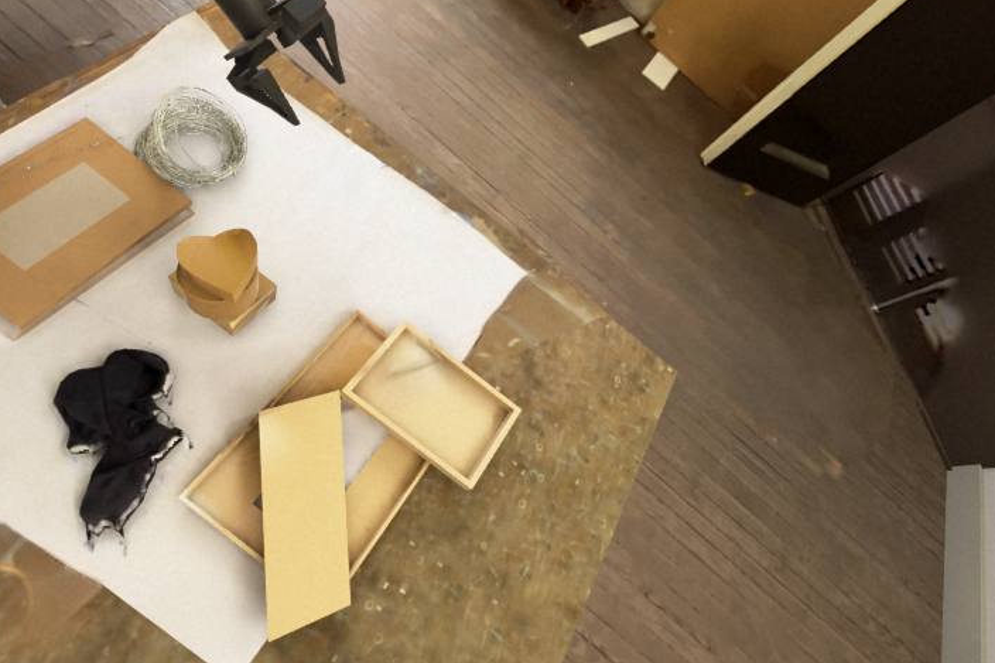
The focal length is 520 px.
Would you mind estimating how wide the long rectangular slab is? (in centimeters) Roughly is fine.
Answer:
Something like 9 cm.
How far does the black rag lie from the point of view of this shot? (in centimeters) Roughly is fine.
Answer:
Maybe 55 cm.
